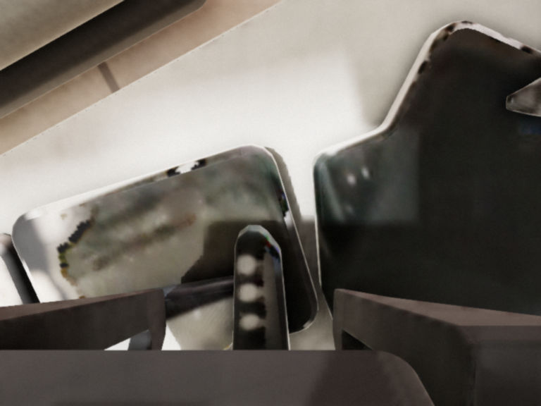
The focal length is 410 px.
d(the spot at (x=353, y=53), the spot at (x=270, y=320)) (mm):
85
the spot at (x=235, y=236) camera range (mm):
131
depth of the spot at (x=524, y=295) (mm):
133
